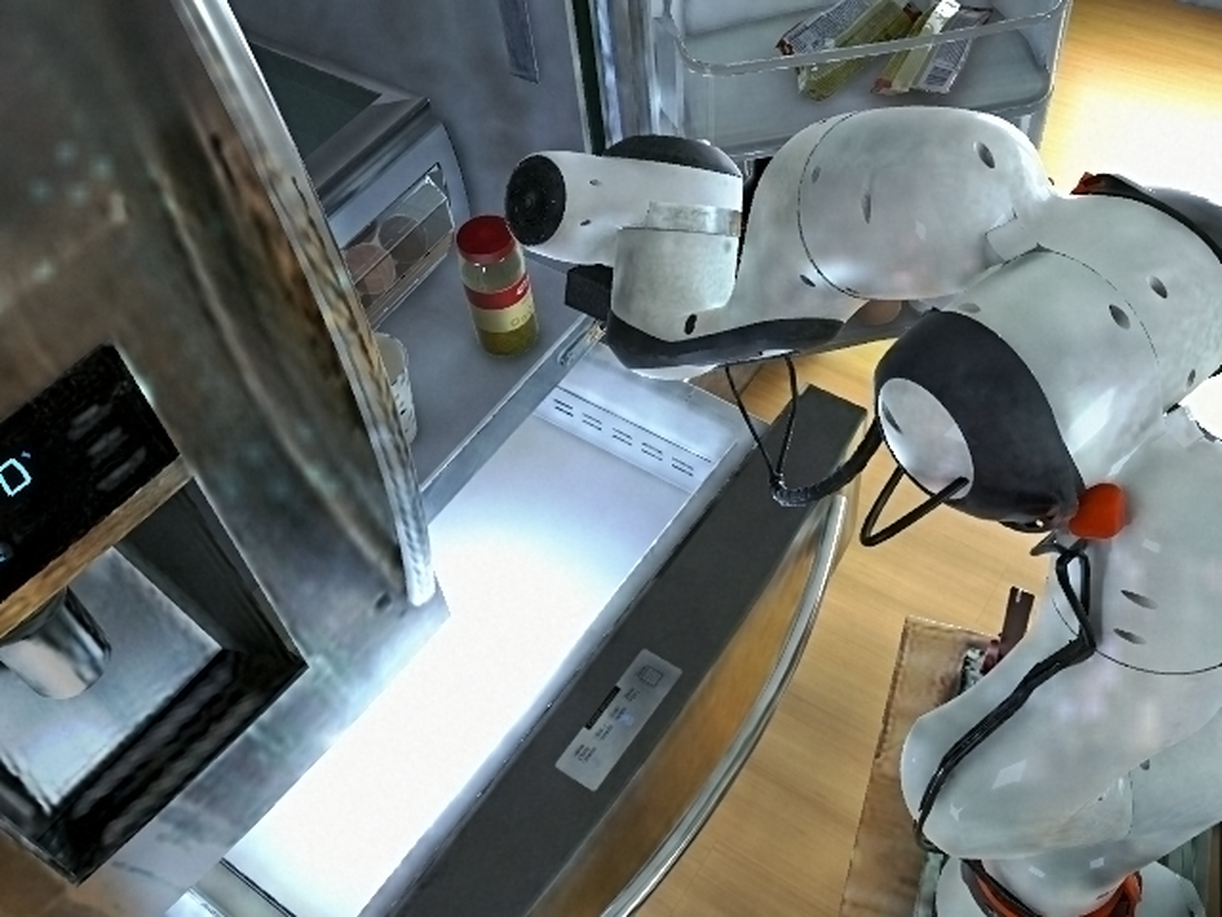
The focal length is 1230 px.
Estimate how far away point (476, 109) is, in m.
1.346
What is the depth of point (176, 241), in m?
0.742
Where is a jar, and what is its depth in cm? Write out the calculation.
Location: (505, 316)
Edges: (469, 307), (530, 295)
Apparent size = √((530 - 469)² + (307 - 295)²) = 62 px
True size ≈ 6.8 cm
Distance = focal length · true size / apparent size = 1230 · 6.8 / 62 = 134.9 cm
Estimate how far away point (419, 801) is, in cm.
129.8
